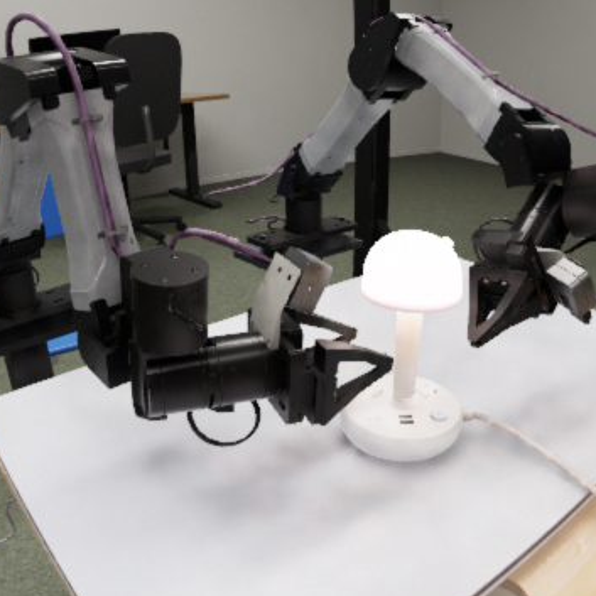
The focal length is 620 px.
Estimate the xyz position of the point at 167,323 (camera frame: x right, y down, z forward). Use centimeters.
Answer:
(-9.0, 1.7, 42.2)

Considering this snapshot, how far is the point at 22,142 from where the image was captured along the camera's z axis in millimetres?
535

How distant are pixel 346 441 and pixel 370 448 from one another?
38 millimetres

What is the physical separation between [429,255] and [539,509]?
0.763 ft

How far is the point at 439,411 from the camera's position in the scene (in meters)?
0.557

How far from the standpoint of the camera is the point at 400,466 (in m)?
0.533

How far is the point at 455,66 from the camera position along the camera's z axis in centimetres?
65.7

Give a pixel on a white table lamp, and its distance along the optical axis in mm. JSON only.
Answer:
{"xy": [402, 402], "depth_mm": 564}

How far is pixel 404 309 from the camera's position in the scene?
19.51 inches

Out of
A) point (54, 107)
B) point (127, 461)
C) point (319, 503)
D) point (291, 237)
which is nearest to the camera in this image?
point (54, 107)

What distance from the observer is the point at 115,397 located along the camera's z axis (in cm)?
63.5

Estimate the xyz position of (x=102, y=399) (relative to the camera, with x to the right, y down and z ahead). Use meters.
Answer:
(-0.211, 0.107, 0.631)

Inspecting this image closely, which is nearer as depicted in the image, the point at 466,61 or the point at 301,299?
the point at 301,299

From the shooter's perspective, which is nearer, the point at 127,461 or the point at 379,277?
the point at 379,277

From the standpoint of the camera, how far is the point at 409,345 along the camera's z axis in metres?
0.541

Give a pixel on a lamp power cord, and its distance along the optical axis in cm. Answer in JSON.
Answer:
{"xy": [488, 419], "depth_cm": 56.5}

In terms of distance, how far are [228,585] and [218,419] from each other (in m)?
0.217

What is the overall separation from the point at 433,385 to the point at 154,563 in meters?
0.326

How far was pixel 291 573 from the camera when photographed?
0.415 m
